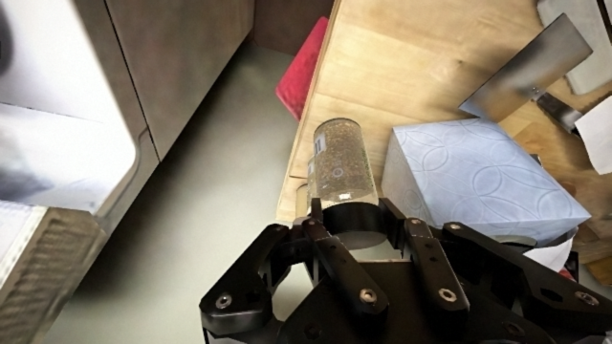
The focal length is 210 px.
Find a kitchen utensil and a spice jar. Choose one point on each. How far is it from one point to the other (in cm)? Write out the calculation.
Kitchen utensil: at (551, 57), depth ≈ 16.6 cm
Spice jar: at (344, 145), depth ≈ 17.4 cm
Offset in the image plane ≈ 17.4 cm
Depth offset = 17.4 - 16.6 = 0.8 cm
Distance = √(offset in the image plane² + depth offset²) = √(17.4² + 0.8²) = 17.4 cm
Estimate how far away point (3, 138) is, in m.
0.26
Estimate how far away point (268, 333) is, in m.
0.07
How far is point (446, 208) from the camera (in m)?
0.18
